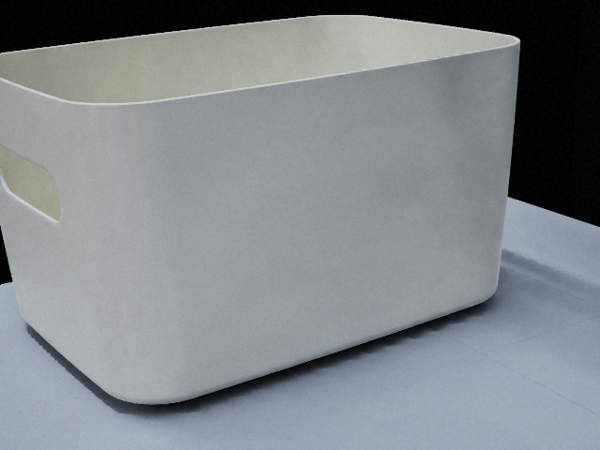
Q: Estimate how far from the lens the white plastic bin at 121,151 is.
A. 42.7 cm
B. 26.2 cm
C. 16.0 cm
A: A. 42.7 cm
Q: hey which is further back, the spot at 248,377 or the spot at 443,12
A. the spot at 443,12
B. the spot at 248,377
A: A. the spot at 443,12
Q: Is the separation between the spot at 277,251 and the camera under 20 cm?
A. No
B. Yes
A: A. No
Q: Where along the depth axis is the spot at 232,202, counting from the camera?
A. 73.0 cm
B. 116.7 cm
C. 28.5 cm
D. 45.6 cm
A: D. 45.6 cm
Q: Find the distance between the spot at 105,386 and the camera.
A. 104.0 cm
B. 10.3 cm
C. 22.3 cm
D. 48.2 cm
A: D. 48.2 cm
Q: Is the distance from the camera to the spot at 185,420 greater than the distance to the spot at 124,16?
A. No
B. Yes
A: A. No
